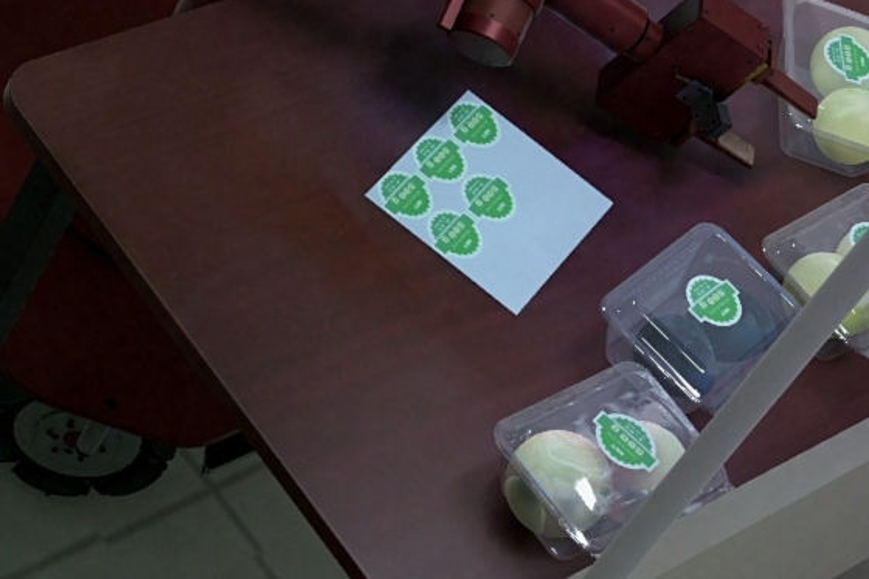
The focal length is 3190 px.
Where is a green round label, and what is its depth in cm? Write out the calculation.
Position in the image: (619, 444)
Edge pixels: (598, 414), (653, 468)
Apparent size = sqrt((653 - 598)^2 + (468 - 414)^2) = 77 px
True size: about 5.8 cm
Depth = focal length * true size / apparent size = 3190 * 5.8 / 77 = 240.3 cm
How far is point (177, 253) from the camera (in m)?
2.480
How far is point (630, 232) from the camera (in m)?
2.717
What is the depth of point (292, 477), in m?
2.385
